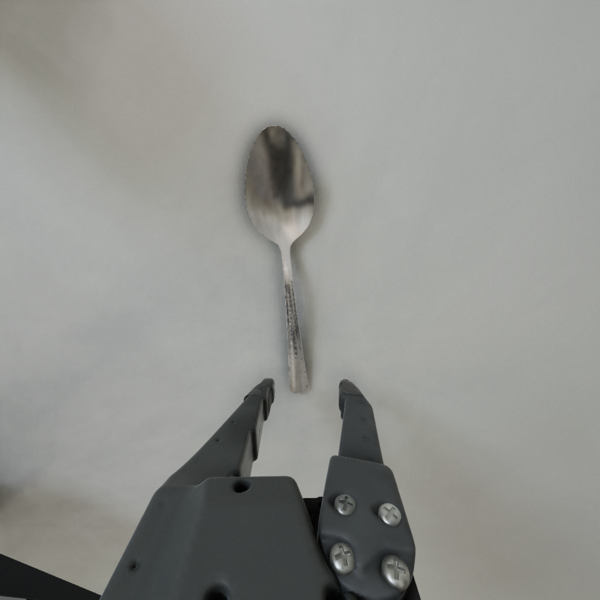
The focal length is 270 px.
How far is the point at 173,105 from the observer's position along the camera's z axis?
0.12m

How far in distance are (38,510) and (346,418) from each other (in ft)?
0.88

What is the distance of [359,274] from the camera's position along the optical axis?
0.479ft

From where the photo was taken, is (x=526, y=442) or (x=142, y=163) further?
(x=526, y=442)

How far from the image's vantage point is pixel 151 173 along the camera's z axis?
125 millimetres

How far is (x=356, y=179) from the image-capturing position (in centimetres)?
12.9

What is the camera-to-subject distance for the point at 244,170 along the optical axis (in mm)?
126

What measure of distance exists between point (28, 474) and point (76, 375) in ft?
0.34

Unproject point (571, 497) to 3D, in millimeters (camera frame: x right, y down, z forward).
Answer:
(225, 164, 220)

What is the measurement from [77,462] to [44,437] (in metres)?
0.03

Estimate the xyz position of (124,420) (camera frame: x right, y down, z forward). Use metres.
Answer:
(-0.117, 0.080, 0.177)

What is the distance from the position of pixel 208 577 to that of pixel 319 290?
11.8cm

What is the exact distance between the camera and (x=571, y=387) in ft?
0.58

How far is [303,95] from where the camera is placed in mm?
116

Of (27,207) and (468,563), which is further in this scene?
(468,563)

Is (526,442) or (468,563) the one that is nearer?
(526,442)

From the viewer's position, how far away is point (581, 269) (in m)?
0.15
